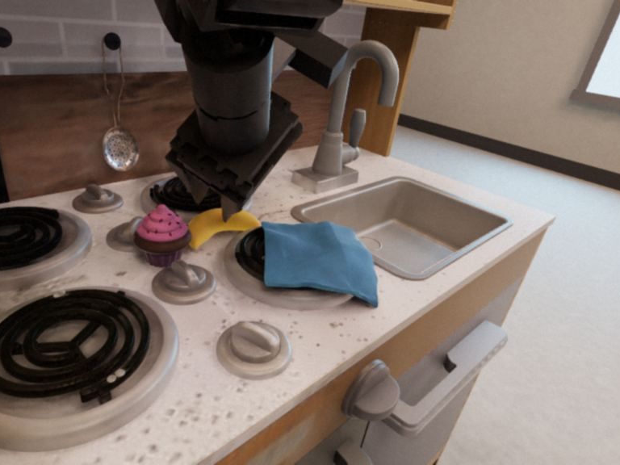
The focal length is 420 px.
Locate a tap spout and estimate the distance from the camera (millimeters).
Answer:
(379,52), 499 millimeters

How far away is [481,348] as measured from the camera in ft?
1.791

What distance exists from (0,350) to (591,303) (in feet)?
5.958

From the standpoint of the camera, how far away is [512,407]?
1103 millimetres

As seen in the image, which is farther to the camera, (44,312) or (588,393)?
(588,393)

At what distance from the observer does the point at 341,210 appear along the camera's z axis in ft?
1.891

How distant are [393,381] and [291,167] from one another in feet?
1.255

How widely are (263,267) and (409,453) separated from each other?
44.3 centimetres

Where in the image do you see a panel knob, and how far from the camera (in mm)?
[380,385], 360 mm

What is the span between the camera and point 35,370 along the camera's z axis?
0.229 meters

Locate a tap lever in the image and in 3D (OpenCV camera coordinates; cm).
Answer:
(355, 127), at (6.4, -15.0, 60.8)

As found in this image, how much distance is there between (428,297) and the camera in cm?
39.3

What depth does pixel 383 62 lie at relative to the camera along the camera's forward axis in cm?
49.9

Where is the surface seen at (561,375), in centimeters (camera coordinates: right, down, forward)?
(69.3, 39.8, 123.7)

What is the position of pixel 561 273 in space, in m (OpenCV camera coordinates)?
(0.995, 0.162, 1.774)

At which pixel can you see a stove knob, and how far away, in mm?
[243, 339], 291 mm

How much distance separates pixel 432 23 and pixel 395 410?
55.1cm

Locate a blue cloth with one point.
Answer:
[338,265]

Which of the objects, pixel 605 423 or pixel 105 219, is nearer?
pixel 105 219

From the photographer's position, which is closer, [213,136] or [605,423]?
[213,136]

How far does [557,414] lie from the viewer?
1.108 m

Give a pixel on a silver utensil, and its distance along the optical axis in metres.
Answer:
[129, 165], 0.503 metres

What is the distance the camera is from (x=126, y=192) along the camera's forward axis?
19.51 inches
